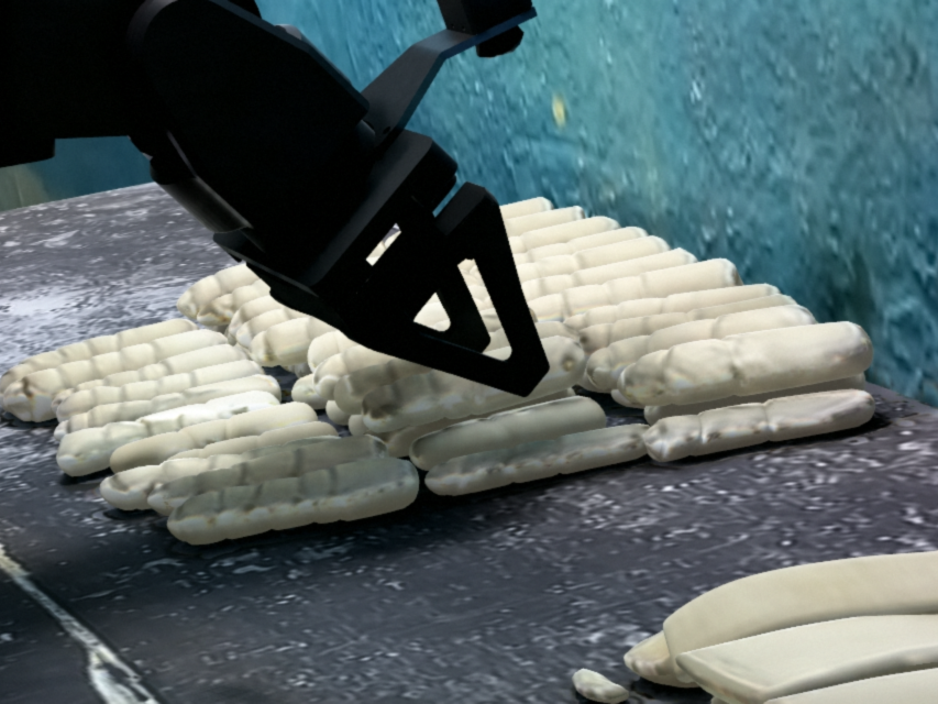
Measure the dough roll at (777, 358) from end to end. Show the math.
Physical size ≈ 9.3 cm
Edge pixels: (617, 385), (871, 343)
Apparent size = √((871 − 617)² + (385 − 343)²) = 257 px
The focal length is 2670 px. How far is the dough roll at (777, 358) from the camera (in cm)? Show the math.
Distance = focal length × physical size / apparent size = 2670 × 9.3 / 257 = 96.6 cm
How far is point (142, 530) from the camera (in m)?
0.94
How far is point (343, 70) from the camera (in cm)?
141.9
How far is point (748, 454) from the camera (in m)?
0.95
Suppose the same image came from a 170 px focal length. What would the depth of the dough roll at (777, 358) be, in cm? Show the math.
Distance = focal length × physical size / apparent size = 170 × 9.3 / 257 = 6.2 cm
